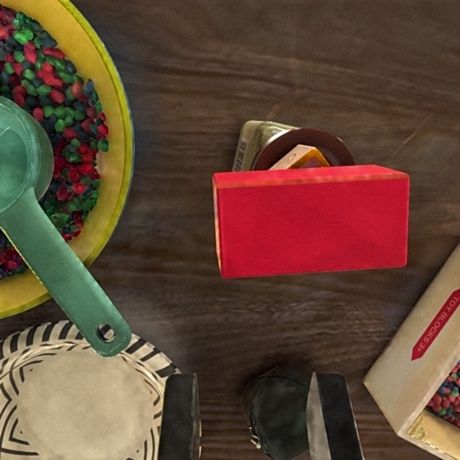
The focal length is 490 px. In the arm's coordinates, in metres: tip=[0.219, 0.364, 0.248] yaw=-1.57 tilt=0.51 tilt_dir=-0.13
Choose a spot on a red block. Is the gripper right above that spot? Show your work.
Red block: at (263, 208)
Going straight down, the gripper lands at: (216, 219)
Offset right in the picture ≈ 0.007 m
Offset up in the picture ≈ 0.037 m
Picture right, in the arm's axes = (cos(yaw), sin(yaw)) = (cos(-1.57), sin(-1.57)) = (0.001, -1.000)
Picture up, in the arm's axes = (-sin(yaw), cos(yaw)) = (1.000, 0.001)
Move = offset right × picture right + offset up × picture up = 0.007 × (0.001, -1.000) + 0.037 × (1.000, 0.001) = (0.037, -0.007) m
Goal = tip + move = (0.219, 0.364) + (0.037, -0.007) = (0.256, 0.357) m
Distance to move = √(0.037² + (-0.007)²) = 0.038 m
Lined up (within 0.02 m)? 0.038 ≥ 0.02, so no
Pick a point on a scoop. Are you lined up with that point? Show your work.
Scoop: at (37, 231)
Going straight down, the gripper lands at: (216, 219)
Offset right in the picture ≈ -0.088 m
Offset up in the picture ≈ 0.011 m (measured in the arm's xy plane; from this camera angle, the point appears below the landing spot)
Picture right, in the arm's axes = (cos(yaw), sin(yaw)) = (cos(-1.57), sin(-1.57)) = (0.001, -1.000)
Picture up, in the arm's axes = (-sin(yaw), cos(yaw)) = (1.000, 0.001)
Move = offset right × picture right + offset up × picture up = -0.088 × (0.001, -1.000) + 0.011 × (1.000, 0.001) = (0.011, 0.088) m
Goal = tip + move = (0.219, 0.364) + (0.011, 0.088) = (0.230, 0.452) m
Distance to move = √(0.011² + 0.088²) = 0.089 m
Lined up (within 0.02 m)? 0.089 ≥ 0.02, so no
